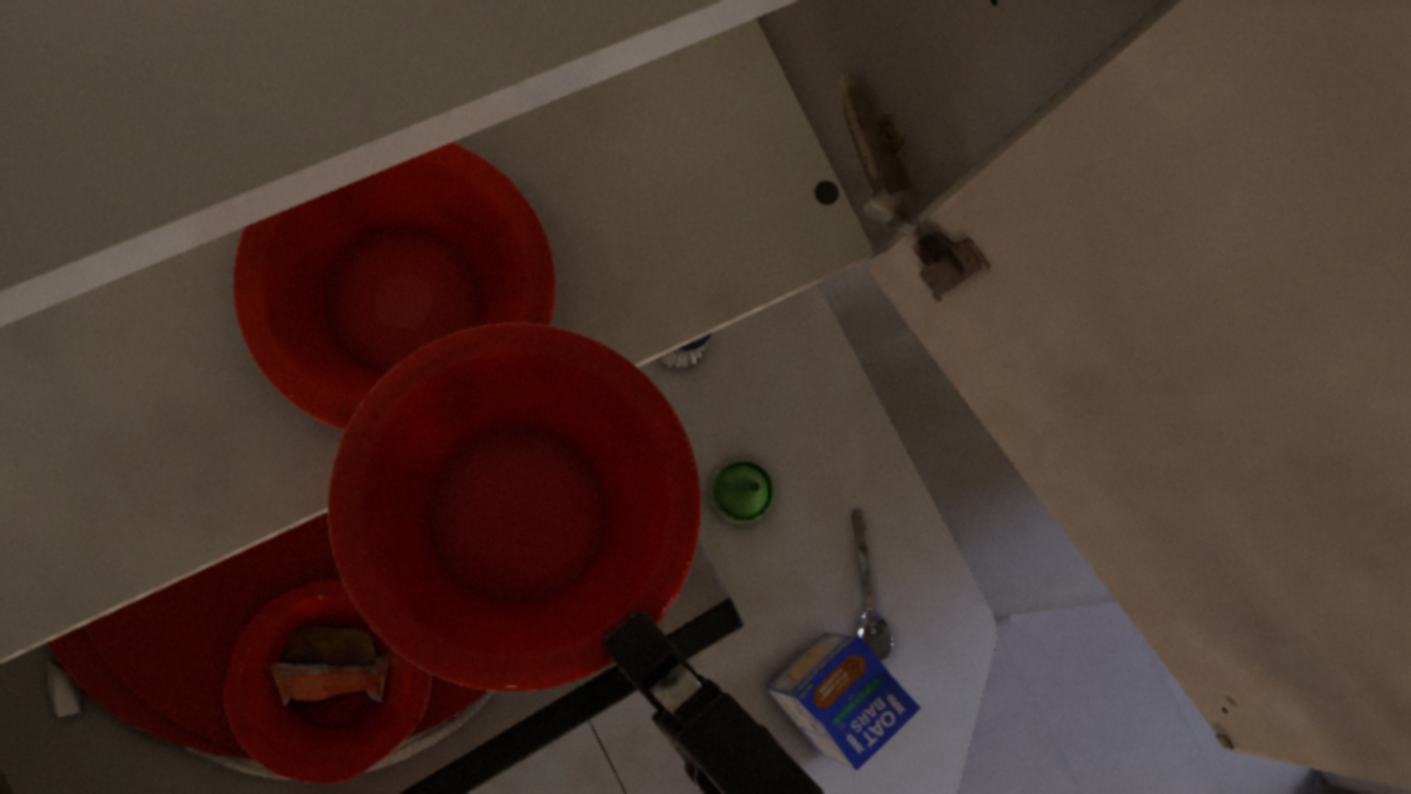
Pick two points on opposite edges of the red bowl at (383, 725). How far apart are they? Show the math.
Actual size: about 14.1 cm
Edge pixels: (249, 621), (381, 758)
Size in the image = sqrt((381 - 249)^2 + (758 - 621)^2) = 190 px
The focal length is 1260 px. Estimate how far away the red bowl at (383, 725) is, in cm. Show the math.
Distance from the camera = focal length * actual size / size in the image = 1260 * 14.1 / 190 = 93.5 cm
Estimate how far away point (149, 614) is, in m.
0.968
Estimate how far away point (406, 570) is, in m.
0.520
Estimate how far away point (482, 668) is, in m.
0.499
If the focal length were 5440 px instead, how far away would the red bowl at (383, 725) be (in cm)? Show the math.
Distance from the camera = focal length * actual size / size in the image = 5440 * 14.1 / 190 = 403.7 cm
